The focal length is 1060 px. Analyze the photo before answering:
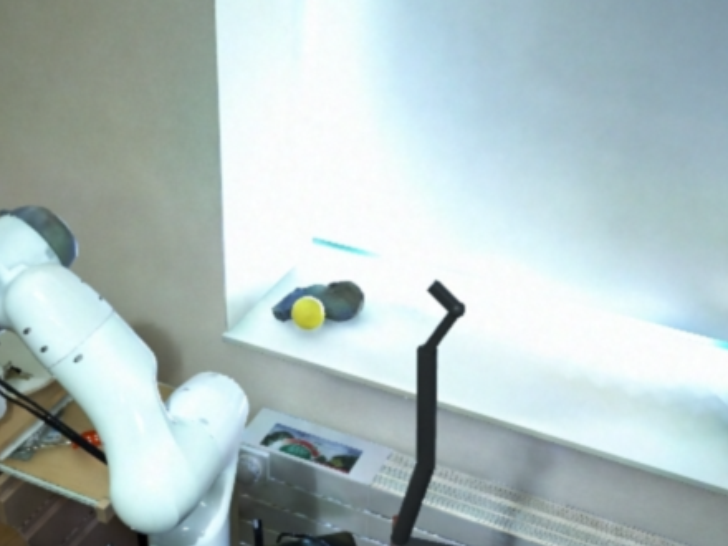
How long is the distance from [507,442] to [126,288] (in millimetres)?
869

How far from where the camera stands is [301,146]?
2334 mm

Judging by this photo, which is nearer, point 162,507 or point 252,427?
point 162,507

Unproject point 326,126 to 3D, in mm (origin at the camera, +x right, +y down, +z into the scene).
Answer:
(-81, -318, 2304)

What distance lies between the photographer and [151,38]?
6.365 feet

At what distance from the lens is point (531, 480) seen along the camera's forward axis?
2065mm

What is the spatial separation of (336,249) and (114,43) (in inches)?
28.34

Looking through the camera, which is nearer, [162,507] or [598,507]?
[162,507]

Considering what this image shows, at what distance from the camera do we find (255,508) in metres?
2.252

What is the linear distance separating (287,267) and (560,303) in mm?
617

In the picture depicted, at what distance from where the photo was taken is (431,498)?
6.743ft

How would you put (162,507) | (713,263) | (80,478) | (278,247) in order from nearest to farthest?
(162,507) → (80,478) → (713,263) → (278,247)

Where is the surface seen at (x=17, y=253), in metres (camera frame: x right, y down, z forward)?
(-0.436, -0.024, 1.329)

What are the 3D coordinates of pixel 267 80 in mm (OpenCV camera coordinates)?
(-192, -383, 2102)

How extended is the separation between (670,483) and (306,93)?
1.087 m

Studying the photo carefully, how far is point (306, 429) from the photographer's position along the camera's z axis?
87.19 inches

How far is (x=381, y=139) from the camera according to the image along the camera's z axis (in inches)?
89.14

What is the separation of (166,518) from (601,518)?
3.433 feet

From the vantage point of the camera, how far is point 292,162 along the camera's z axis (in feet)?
7.568

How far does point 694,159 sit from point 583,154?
0.210 metres

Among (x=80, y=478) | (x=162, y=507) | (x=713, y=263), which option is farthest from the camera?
(x=713, y=263)

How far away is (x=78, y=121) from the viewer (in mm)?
2108

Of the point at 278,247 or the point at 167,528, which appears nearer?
the point at 167,528
